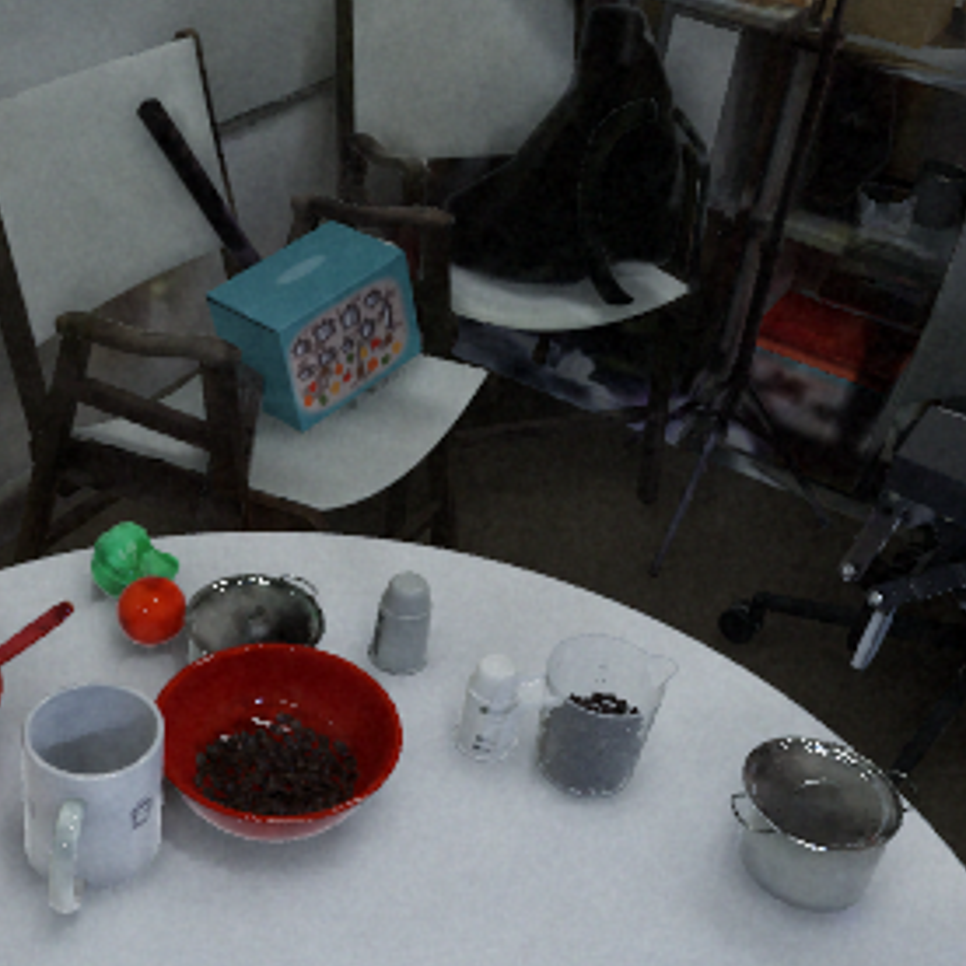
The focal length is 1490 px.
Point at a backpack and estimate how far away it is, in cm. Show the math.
Pixel: (540, 229)
Endpoints: (567, 286), (600, 4)
Apparent size = sqrt((600 - 567)**2 + (286 - 4)**2) = 284 px
Real size ~ 45.1 cm
Distance = focal length * real size / apparent size = 1490 * 45.1 / 284 = 236.6 cm
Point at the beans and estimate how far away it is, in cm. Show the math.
Pixel: (306, 768)
Endpoints: (196, 763), (356, 763)
Apparent size = 356 - 196 = 160 px
Real size ~ 10.5 cm
Distance = focal length * real size / apparent size = 1490 * 10.5 / 160 = 97.8 cm
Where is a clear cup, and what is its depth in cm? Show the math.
Pixel: (579, 764)
Endpoints: (546, 778), (606, 633)
Apparent size = sqrt((606 - 546)**2 + (778 - 633)**2) = 157 px
Real size ~ 10.7 cm
Distance = focal length * real size / apparent size = 1490 * 10.7 / 157 = 101.5 cm
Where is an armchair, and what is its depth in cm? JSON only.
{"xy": [89, 236], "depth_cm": 195.1}
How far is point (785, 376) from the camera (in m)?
2.66
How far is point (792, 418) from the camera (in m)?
2.69
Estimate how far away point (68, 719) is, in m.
0.91
